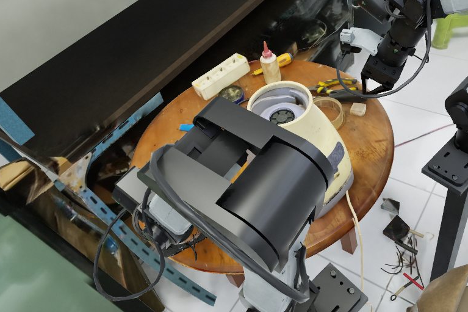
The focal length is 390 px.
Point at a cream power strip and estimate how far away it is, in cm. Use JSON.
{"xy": [226, 69], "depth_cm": 103.7}
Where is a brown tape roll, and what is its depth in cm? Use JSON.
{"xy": [337, 123], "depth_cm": 85.8}
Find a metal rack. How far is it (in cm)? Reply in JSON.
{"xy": [62, 86], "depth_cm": 110.6}
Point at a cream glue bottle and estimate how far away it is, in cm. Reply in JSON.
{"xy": [270, 68], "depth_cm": 97.0}
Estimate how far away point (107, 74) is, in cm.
110.7
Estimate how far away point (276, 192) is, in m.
0.28
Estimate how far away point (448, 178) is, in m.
0.70
